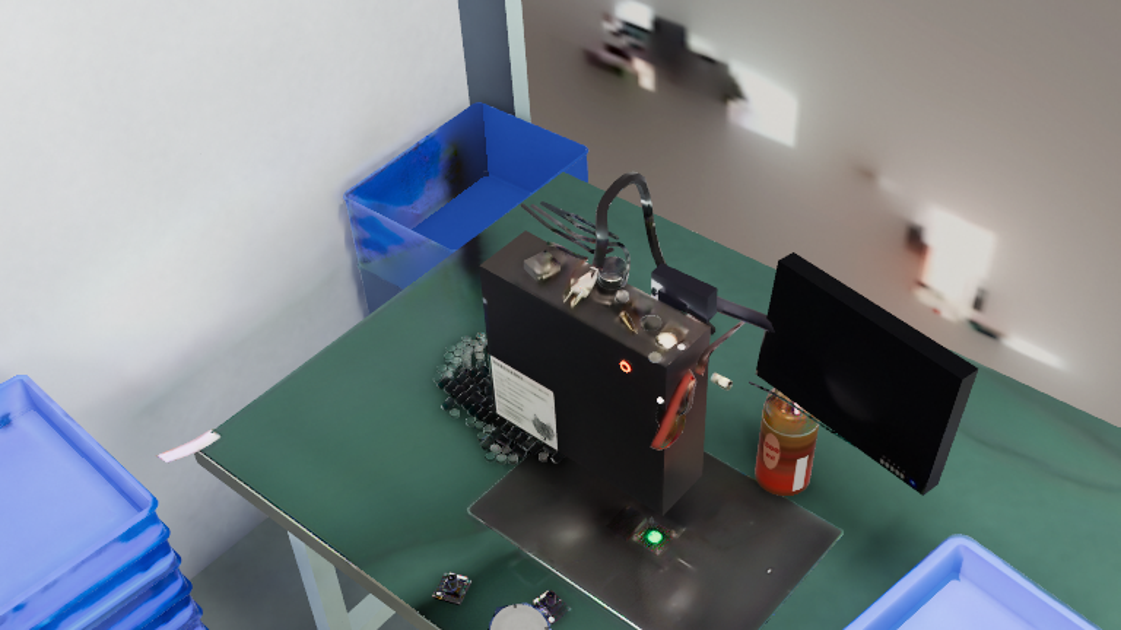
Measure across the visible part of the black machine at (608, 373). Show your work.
True size ≈ 30.5 cm
Opposite edges: (481, 295), (704, 432)
Apparent size = √((704 − 481)² + (432 − 295)²) = 262 px
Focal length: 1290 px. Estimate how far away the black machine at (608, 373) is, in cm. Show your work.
Distance = focal length × true size / apparent size = 1290 × 30.5 / 262 = 150.2 cm
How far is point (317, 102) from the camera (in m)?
2.28
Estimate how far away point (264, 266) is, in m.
2.35
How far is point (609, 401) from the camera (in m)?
1.45
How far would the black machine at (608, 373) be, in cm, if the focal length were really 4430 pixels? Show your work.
Distance = focal length × true size / apparent size = 4430 × 30.5 / 262 = 515.7 cm
